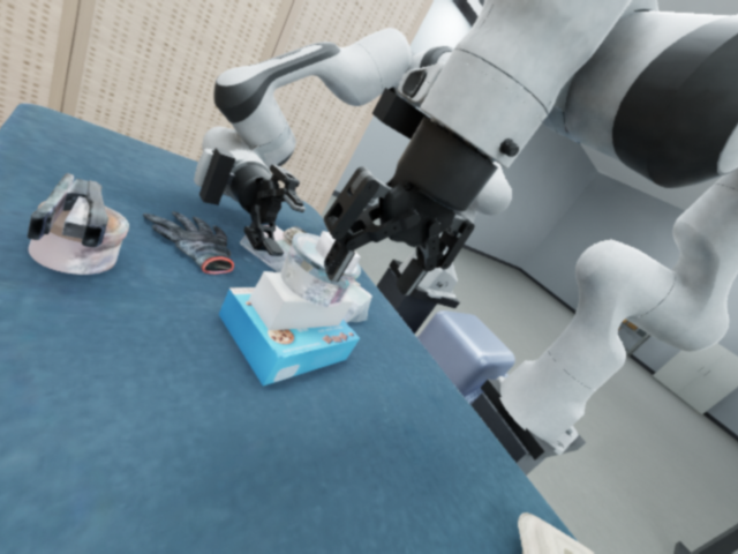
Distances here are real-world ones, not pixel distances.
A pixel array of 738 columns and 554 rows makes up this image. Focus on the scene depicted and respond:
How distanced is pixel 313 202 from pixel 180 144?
604 mm

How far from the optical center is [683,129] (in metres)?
0.187

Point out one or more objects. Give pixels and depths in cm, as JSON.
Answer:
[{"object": "white rectangular box", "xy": [269, 289], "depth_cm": 45.4}, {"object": "clear round tub", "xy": [326, 296], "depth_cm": 46.0}, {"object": "round container", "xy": [50, 249], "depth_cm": 41.5}, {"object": "gray knitted glove", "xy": [205, 244], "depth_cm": 60.1}, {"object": "blue cookie box", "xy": [283, 358], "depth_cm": 42.3}]

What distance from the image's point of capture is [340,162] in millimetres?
1645

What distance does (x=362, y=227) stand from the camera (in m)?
0.305

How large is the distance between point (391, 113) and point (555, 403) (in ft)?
1.991

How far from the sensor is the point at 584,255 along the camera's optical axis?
590 mm

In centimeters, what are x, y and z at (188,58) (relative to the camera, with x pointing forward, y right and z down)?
(116.9, -60.8, -74.3)

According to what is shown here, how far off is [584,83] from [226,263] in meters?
0.577

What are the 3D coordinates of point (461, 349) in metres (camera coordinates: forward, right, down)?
(0.847, 0.245, 0.188)

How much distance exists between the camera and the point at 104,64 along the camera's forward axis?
108.8 centimetres

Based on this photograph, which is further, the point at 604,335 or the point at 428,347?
the point at 428,347

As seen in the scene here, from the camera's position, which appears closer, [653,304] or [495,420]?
[653,304]

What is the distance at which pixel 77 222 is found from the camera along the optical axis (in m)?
0.387

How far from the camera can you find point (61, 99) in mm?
1095

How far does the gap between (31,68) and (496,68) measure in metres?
1.410

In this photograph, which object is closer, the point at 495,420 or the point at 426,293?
the point at 495,420

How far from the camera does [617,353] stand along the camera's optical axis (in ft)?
1.850
